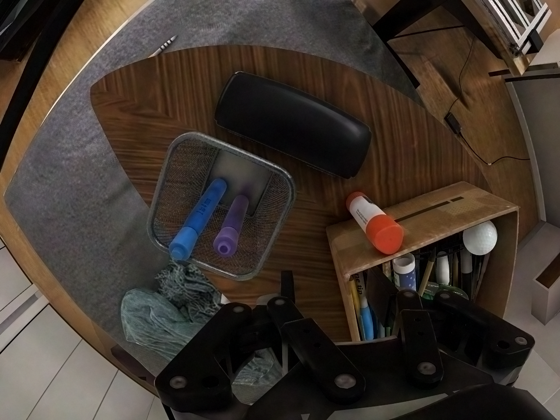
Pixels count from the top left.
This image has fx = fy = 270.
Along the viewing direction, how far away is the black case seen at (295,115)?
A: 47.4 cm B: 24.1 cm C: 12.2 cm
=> B: 24.1 cm
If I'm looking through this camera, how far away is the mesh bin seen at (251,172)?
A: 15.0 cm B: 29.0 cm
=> B: 29.0 cm
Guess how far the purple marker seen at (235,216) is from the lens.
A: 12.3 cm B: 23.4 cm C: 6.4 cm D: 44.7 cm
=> B: 23.4 cm
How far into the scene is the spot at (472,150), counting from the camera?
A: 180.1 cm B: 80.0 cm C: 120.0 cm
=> C: 120.0 cm
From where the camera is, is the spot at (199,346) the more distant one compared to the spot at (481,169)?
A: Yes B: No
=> B: No
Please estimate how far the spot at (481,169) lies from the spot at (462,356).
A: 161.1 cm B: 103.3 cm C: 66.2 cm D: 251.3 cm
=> A: 161.1 cm
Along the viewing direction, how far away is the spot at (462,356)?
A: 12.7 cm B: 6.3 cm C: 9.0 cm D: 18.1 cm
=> C: 9.0 cm
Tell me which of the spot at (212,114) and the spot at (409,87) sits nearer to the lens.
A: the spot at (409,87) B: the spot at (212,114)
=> B: the spot at (212,114)
